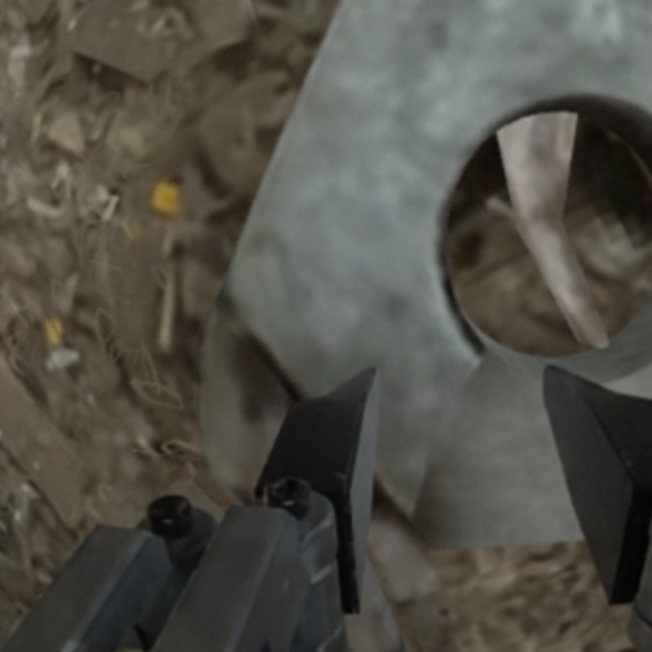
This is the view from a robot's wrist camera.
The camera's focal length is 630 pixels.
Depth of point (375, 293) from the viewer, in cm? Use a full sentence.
Looking through the camera, point (375, 293) is about 15.2 cm away.

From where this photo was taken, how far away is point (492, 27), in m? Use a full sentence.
The z-distance from the camera to point (492, 27) is 0.138 m.

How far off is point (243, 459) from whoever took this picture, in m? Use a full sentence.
Point (243, 459) sits 0.199 m from the camera.

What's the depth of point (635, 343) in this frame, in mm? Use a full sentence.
From where the picture was taken, point (635, 343) is about 163 mm away.

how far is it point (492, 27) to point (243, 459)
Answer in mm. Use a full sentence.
Point (243, 459) lies at a distance from point (492, 27) of about 146 mm.

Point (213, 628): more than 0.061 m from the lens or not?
nope

